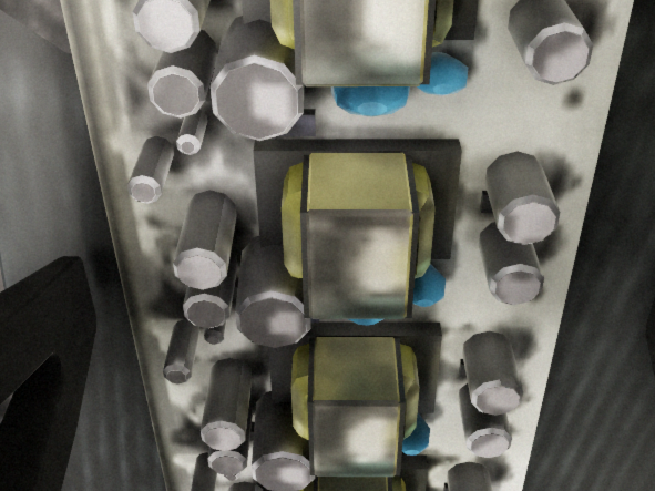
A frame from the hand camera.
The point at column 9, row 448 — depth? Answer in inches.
4.1 inches
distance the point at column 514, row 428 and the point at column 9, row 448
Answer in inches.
3.3 inches
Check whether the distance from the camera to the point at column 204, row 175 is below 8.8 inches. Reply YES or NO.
YES
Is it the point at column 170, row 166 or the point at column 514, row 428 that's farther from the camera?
the point at column 514, row 428
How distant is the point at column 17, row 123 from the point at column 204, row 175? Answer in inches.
1.1 inches
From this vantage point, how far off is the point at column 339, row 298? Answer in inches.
3.9 inches
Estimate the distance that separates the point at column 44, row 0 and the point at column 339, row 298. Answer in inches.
2.1 inches
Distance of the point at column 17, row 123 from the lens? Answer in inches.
4.3 inches
